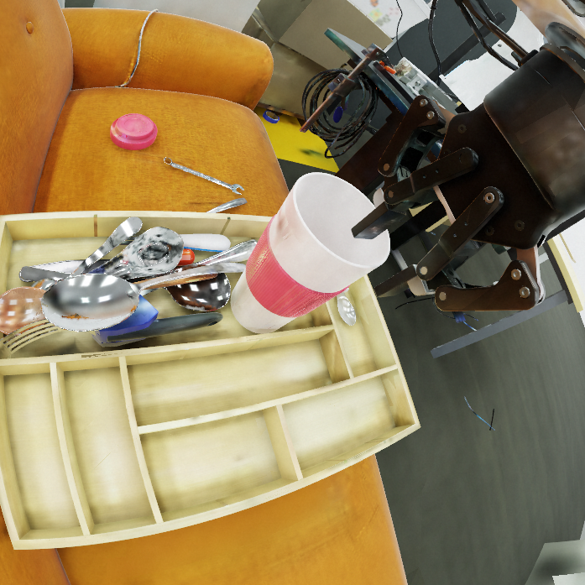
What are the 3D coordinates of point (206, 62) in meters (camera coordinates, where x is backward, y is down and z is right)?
(-0.636, -0.587, -0.219)

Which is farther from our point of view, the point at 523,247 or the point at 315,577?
the point at 315,577

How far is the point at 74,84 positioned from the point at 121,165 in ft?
1.090

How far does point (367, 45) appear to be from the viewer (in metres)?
1.168

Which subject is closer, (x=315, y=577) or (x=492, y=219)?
(x=492, y=219)

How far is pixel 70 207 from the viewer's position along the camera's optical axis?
0.403 meters

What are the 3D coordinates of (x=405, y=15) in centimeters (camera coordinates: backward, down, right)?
(-103.1, -132.6, 54.4)

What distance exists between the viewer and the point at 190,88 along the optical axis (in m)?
0.670

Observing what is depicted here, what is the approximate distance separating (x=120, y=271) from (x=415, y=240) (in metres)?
1.892

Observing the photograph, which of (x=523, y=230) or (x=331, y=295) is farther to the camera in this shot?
(x=331, y=295)

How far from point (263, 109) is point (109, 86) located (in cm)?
126.3

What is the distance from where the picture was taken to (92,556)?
22.9 cm

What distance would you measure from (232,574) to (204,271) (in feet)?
1.275

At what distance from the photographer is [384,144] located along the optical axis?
0.602 metres

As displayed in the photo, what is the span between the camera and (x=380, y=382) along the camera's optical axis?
397 mm

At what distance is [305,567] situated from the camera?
1.104 feet

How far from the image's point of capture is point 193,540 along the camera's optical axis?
29.4cm

